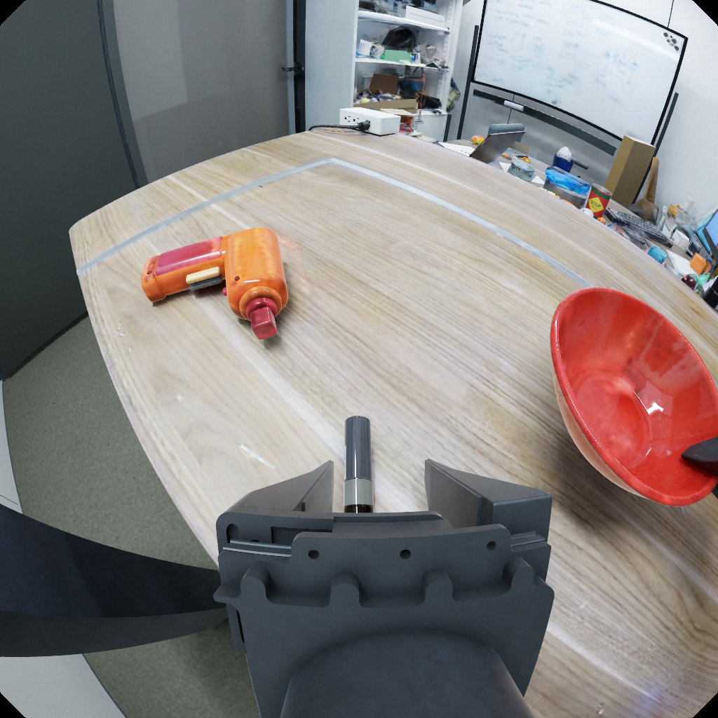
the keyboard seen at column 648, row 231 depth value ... 0.753 metres
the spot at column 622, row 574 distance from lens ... 0.156 metres
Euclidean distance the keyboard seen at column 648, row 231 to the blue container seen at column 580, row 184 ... 0.335 metres
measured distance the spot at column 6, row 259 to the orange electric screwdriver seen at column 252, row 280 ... 1.768 metres
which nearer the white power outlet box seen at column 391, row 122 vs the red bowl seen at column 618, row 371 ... The red bowl
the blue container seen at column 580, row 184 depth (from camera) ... 0.711 metres
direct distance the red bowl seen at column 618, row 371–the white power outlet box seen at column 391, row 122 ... 0.715 metres
